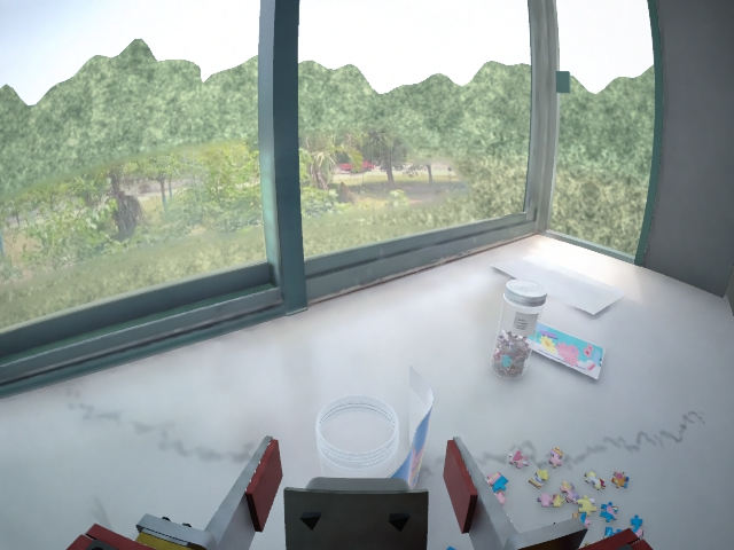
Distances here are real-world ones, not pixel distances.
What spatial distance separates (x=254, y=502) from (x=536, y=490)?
273mm

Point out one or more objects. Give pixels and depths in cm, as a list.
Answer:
- colourful picture card (587, 351): 43.3 cm
- curled picture sheet (424, 402): 25.8 cm
- white paper sheet (572, 283): 67.3 cm
- clear jar (518, 348): 37.3 cm

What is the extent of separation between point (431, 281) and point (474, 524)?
613 millimetres

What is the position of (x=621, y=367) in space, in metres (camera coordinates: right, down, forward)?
(0.392, 0.142, 0.388)

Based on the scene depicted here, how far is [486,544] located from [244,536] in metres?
0.086

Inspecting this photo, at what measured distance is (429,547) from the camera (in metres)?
0.198

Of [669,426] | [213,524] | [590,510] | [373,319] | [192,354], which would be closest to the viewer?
[213,524]

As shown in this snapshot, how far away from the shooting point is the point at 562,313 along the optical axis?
55.2 centimetres

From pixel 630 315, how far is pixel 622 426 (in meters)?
0.354

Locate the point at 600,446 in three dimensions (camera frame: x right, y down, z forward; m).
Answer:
(0.261, 0.192, 0.268)

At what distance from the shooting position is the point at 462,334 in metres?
0.502

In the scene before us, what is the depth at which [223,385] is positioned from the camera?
381mm

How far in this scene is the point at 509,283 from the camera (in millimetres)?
380

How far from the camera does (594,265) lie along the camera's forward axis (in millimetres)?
800

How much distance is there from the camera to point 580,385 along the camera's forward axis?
0.366m

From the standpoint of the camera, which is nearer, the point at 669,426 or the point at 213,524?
the point at 213,524

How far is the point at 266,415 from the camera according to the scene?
34.0 centimetres

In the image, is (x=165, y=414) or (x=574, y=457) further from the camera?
(x=165, y=414)
